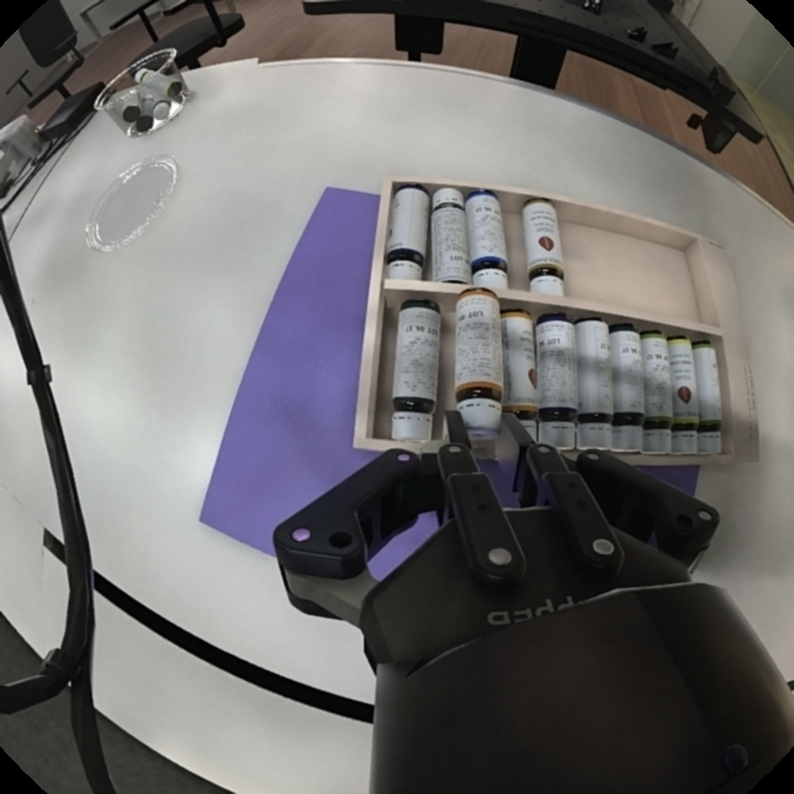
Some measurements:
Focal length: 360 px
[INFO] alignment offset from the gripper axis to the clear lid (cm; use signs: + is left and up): (31.7, 15.2)
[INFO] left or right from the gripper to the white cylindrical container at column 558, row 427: right
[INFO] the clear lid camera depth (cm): 25.8
